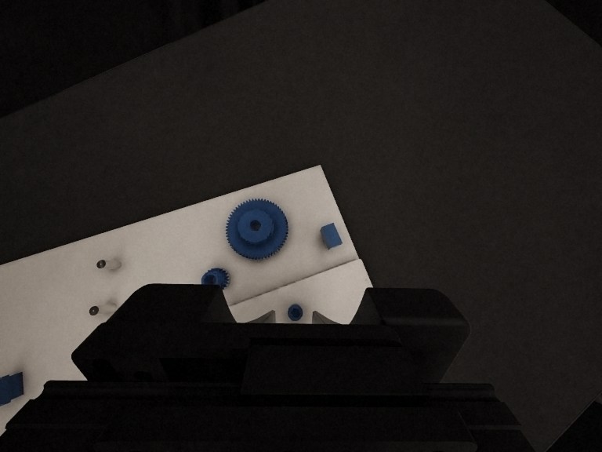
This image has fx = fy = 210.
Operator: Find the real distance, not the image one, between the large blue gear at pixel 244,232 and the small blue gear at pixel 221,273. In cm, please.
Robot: 4.4
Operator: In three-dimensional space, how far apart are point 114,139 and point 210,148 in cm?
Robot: 11.4
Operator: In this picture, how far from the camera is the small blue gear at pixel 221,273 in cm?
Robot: 19.7
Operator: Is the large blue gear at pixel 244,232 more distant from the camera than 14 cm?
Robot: yes
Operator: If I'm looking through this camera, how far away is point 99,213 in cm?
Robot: 22.4
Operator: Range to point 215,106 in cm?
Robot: 25.9
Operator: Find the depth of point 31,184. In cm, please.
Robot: 23.0
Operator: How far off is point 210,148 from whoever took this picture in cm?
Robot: 24.5
